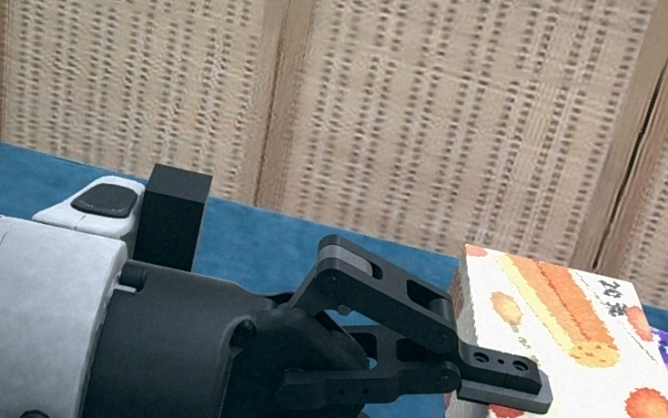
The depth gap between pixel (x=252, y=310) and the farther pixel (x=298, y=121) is 1.11 meters.
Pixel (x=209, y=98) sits 1.53 meters from the camera.
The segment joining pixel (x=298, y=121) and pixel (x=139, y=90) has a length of 0.26 meters.
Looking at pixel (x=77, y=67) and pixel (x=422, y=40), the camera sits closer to pixel (x=422, y=40).
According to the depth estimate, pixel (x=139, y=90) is 1.57 meters from the camera.
